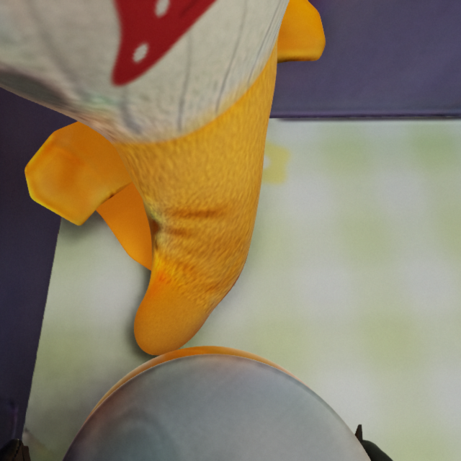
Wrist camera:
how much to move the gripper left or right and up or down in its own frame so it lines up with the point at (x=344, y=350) right by 6.3 cm, down by 1.8 cm
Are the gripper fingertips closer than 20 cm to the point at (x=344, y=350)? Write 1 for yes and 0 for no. 1
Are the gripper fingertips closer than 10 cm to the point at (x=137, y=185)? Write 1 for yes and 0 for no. 1
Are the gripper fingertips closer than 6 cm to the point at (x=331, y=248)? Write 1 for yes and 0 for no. 0
